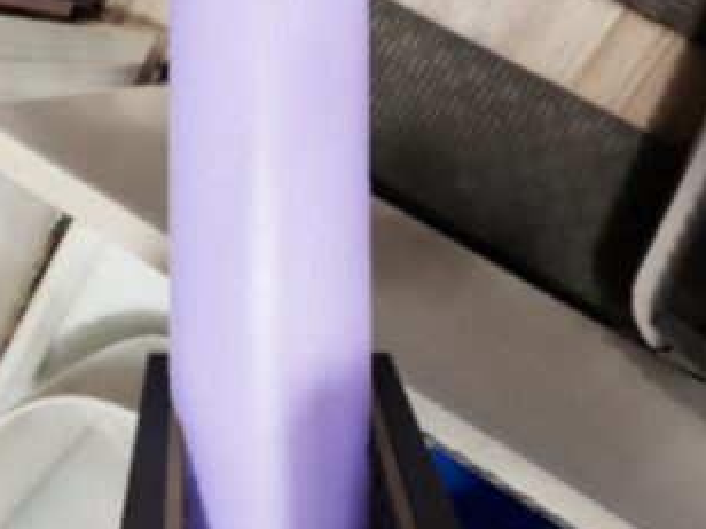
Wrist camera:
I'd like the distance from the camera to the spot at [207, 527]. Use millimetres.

~101 millimetres

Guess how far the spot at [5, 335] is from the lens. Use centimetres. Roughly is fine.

~70 centimetres

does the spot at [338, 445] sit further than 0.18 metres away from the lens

no

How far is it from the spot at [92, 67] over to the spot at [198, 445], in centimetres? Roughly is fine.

~49 centimetres

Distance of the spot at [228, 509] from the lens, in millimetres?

~99 millimetres

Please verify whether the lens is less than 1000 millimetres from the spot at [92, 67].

yes

